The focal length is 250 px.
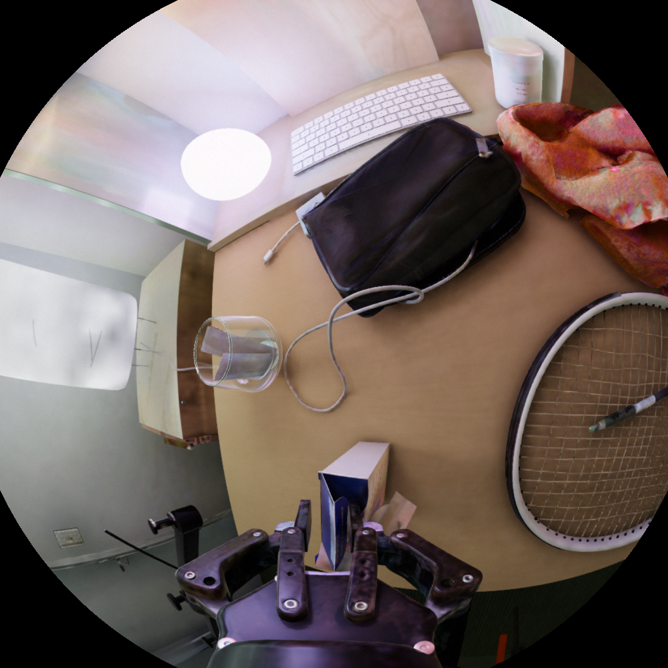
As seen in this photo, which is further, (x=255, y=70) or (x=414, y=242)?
(x=255, y=70)

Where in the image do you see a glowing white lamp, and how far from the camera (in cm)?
[239, 162], 31.9 cm

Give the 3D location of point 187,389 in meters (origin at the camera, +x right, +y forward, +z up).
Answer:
(-0.373, 0.563, -0.140)

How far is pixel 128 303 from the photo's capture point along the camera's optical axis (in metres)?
0.49

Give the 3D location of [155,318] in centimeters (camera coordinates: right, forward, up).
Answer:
(-56.0, 66.0, 5.0)

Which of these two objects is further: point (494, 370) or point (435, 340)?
point (435, 340)

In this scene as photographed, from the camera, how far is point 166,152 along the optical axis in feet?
1.04

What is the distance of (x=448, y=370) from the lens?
22.8cm

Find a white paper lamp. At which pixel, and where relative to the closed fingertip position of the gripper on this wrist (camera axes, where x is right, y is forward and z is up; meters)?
(55,314), offset (-0.584, 0.150, 0.170)

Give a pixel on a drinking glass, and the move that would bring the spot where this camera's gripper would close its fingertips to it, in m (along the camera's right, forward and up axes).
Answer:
[246,346], offset (-0.089, 0.105, 0.114)

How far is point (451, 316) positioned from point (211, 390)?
0.62 metres

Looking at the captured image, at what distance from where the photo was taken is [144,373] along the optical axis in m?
0.69

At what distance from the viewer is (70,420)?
593mm

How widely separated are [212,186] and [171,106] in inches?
11.76

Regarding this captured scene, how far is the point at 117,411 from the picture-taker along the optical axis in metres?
0.81

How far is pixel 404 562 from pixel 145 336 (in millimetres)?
916

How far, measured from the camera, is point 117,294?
0.47m

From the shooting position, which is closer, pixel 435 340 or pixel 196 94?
pixel 435 340

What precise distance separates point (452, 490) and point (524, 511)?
8.2 cm

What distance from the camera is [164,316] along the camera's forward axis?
2.037ft

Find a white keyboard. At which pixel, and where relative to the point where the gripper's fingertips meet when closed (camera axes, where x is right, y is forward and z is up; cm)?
[426, 95], offset (13.4, 7.7, 46.5)

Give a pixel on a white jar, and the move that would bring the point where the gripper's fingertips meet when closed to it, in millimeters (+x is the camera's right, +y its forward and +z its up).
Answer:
(504,103), offset (219, 20, 420)
